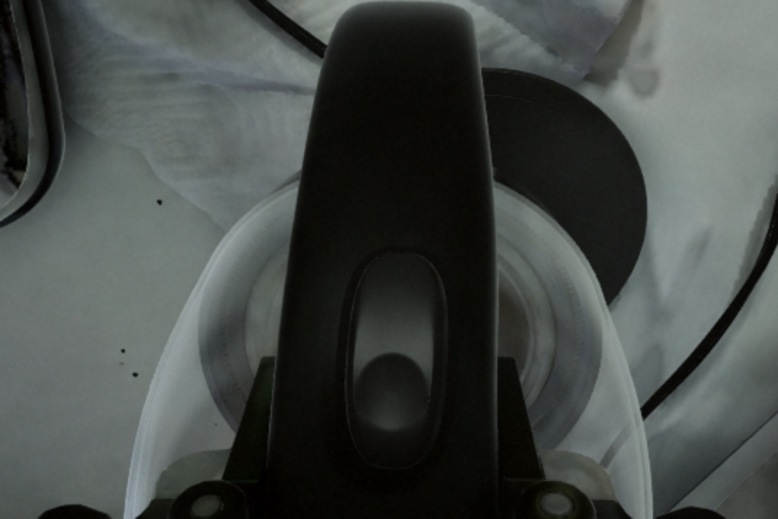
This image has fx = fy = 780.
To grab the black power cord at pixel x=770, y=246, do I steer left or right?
right
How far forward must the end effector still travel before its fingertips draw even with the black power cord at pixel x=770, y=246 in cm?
14.4
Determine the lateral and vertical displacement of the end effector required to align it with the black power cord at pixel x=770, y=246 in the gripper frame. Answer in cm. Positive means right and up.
[15.1, -4.0]
